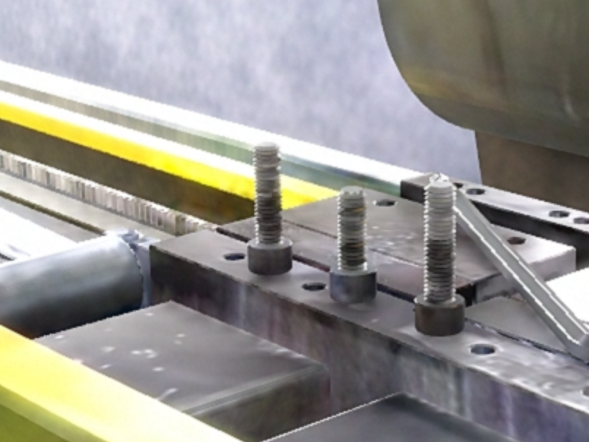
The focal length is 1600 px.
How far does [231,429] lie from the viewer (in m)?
0.508

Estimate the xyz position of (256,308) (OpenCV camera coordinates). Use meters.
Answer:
(-0.013, 0.030, 0.556)

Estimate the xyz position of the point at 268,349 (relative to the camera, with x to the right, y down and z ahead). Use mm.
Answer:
(-9, 44, 546)

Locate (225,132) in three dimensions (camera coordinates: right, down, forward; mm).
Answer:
(-85, -109, 1992)

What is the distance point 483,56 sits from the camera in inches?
34.17

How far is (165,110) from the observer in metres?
2.116

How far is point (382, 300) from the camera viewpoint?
1.760 feet

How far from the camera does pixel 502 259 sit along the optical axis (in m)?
0.550

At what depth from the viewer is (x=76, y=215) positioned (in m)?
2.056

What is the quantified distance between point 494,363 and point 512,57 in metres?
0.395

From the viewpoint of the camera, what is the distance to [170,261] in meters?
0.592

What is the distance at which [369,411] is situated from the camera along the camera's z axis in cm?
48.8

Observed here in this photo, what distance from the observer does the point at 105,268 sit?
944 millimetres
